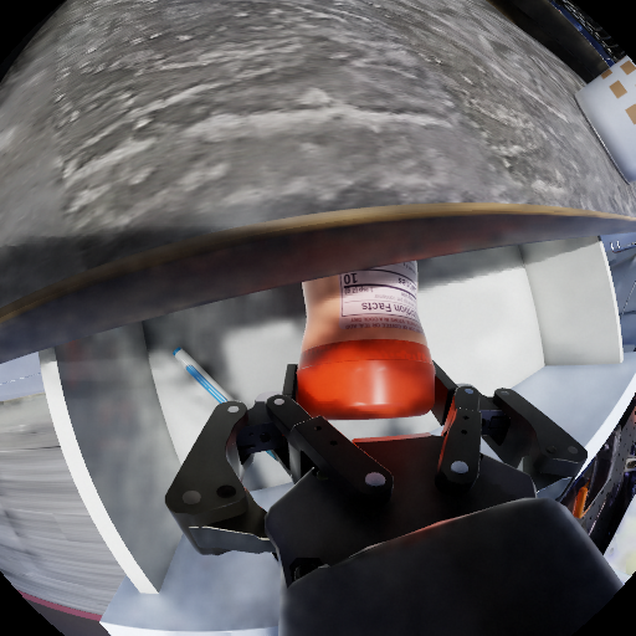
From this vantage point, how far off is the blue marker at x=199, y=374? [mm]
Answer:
Depth: 192 mm.
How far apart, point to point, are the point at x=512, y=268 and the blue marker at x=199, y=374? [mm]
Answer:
Estimated: 351 mm.
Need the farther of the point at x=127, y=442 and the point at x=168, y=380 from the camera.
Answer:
The point at x=168, y=380 lies farther out.
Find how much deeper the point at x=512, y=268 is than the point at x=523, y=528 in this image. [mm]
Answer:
253 mm.
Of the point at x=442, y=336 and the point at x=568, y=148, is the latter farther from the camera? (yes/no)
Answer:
No
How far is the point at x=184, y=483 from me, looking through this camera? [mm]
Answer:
Looks like 64 mm.
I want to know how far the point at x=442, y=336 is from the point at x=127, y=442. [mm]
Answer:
Roughly 265 mm in a straight line.
